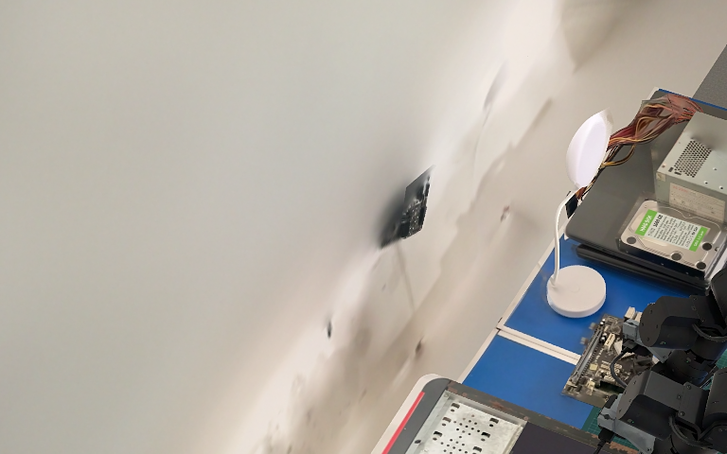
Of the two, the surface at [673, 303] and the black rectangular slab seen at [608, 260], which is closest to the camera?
the surface at [673, 303]
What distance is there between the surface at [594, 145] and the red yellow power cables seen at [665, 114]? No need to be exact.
0.3 m
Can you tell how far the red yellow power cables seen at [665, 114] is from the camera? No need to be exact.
2.8 m
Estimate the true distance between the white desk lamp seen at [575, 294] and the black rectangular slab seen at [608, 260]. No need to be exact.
0.1 m
